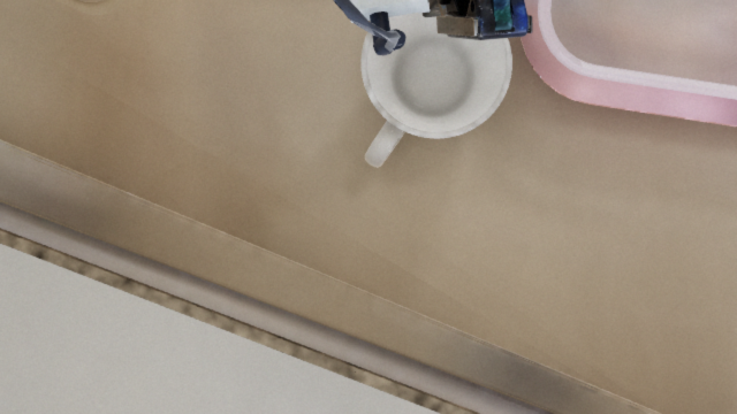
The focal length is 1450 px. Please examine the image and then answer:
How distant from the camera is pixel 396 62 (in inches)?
37.19

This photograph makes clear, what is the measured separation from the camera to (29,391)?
2.436 ft

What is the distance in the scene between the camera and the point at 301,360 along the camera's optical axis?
0.737m

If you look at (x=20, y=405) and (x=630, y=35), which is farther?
(x=630, y=35)

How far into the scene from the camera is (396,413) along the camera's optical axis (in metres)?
0.734

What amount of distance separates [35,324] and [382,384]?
18.2cm

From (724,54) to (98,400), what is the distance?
44.5cm

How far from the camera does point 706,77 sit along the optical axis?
2.982 ft

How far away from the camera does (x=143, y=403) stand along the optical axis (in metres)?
0.740

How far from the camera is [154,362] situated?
0.740 metres

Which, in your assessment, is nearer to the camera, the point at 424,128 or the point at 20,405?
the point at 20,405

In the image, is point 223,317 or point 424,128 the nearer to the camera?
point 223,317

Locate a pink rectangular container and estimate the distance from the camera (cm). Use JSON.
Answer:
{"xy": [541, 56], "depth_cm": 91.3}

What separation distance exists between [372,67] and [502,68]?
8.0cm

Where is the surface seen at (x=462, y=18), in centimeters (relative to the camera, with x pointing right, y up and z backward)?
(4.9, 9.9, -75.9)

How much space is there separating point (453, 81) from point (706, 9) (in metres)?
0.167

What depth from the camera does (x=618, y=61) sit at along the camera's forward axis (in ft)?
2.988

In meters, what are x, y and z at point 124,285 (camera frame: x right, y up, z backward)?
(-0.125, -0.040, -0.742)
